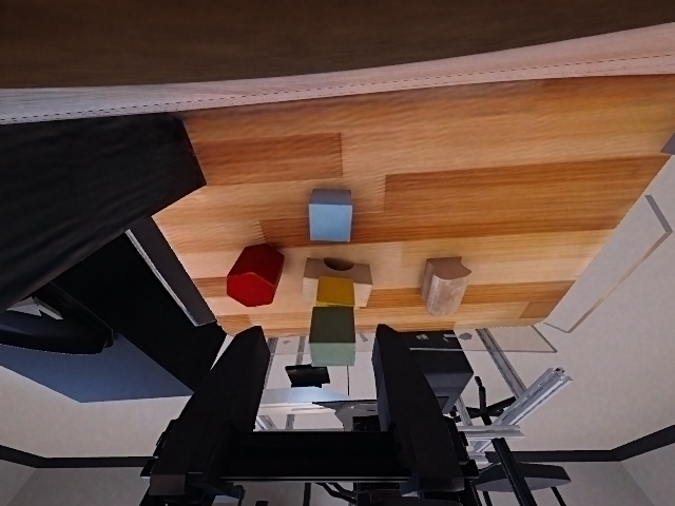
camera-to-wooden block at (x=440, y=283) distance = 18.3cm.
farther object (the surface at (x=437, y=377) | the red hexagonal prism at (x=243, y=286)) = The surface at (x=437, y=377).
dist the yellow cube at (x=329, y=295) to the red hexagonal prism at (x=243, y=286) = 6.9cm.
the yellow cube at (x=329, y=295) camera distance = 16.1cm.
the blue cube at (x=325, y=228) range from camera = 15.1cm.
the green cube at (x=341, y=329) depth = 14.1cm.
